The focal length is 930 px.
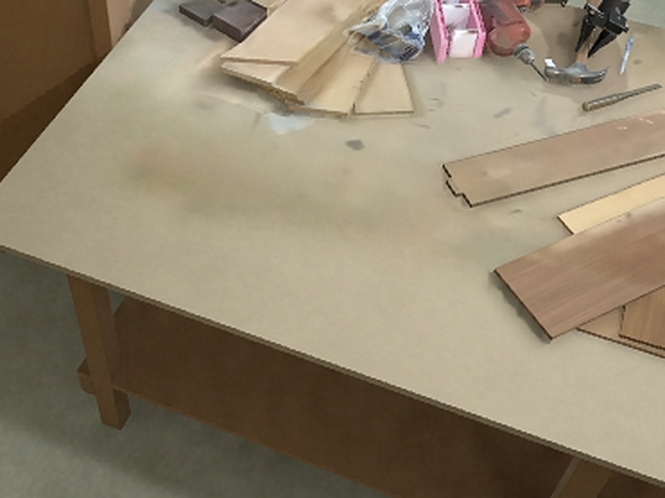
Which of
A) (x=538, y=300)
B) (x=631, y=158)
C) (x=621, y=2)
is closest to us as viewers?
(x=538, y=300)

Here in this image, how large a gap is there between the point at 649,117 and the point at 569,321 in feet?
2.072

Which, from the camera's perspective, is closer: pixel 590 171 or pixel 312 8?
pixel 590 171

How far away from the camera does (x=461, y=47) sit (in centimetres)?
218.2

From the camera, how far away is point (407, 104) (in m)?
2.070

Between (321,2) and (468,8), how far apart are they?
343 mm

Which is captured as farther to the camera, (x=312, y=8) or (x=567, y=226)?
(x=312, y=8)

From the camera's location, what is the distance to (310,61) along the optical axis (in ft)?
6.861

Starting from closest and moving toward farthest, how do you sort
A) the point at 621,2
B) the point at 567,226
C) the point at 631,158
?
the point at 567,226 < the point at 631,158 < the point at 621,2

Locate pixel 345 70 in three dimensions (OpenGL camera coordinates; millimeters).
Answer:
(27, 403, -2116)

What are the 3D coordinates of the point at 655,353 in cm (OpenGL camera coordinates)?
(56.2, -18.4, -168.6)

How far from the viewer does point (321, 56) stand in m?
2.106

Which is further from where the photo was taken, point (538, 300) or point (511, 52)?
point (511, 52)

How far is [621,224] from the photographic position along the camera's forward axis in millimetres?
1855

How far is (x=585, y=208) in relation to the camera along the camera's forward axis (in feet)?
6.239

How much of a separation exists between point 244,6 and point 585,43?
0.797 metres

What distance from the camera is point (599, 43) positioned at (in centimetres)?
217.4

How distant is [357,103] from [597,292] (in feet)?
2.192

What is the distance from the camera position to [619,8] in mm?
2134

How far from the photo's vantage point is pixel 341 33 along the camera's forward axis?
2.165m

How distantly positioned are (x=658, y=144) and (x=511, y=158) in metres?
0.320

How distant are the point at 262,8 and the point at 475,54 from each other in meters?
0.513

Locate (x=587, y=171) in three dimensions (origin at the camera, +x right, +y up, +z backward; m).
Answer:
(0.520, 0.160, -1.967)
